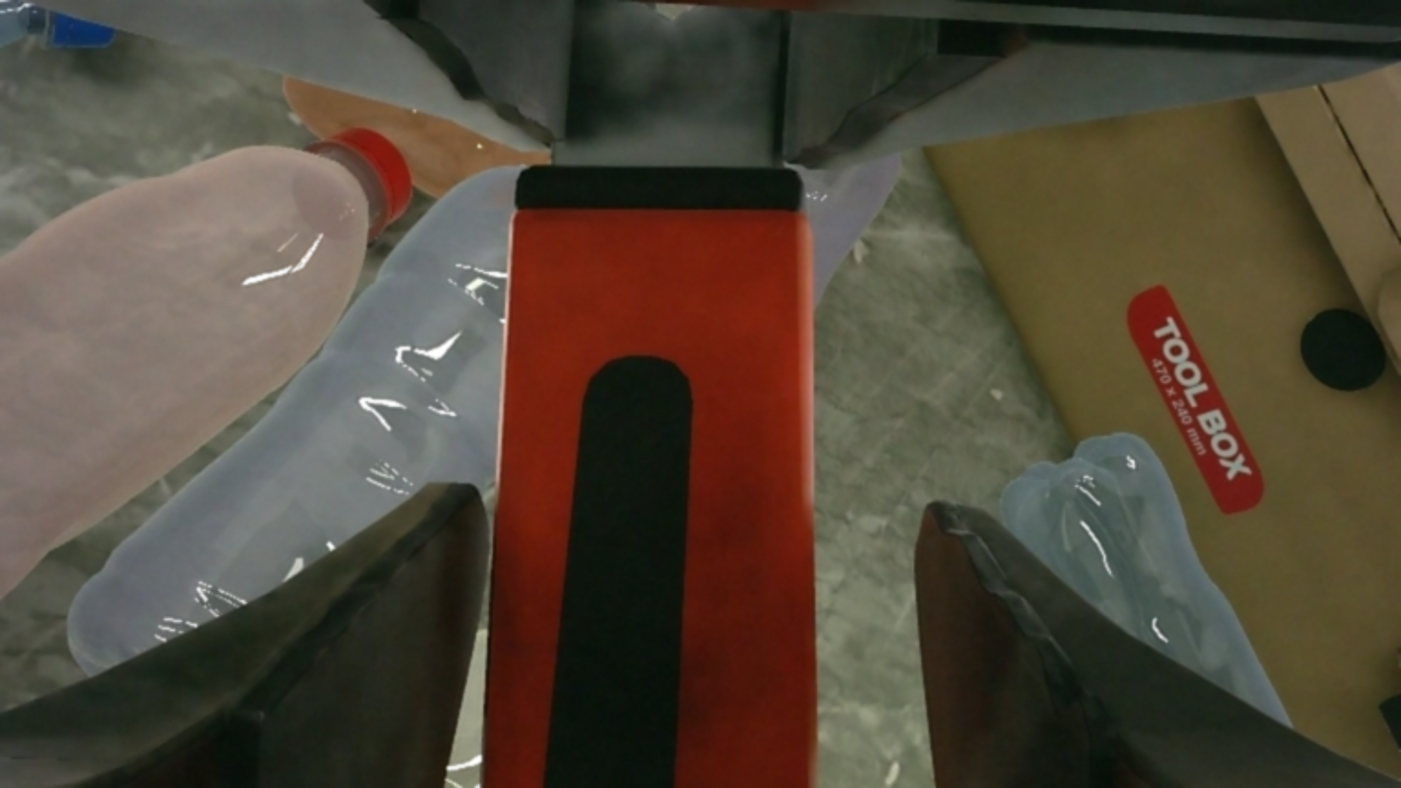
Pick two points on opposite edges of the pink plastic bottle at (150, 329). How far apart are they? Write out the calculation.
True span ≈ 6.0 cm
Endpoints: (62, 213), (225, 428)
Span in the image = sqrt((225 - 62)^2 + (428 - 213)^2) = 270 px
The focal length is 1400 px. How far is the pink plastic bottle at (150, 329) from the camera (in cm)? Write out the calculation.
Distance = focal length * true span / span in the image = 1400 * 6.0 / 270 = 31.1 cm
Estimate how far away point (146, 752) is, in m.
0.08
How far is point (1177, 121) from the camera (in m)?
0.45
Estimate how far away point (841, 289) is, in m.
0.51
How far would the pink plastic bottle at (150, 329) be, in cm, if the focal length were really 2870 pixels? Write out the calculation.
Distance = focal length * true span / span in the image = 2870 * 6.0 / 270 = 63.8 cm
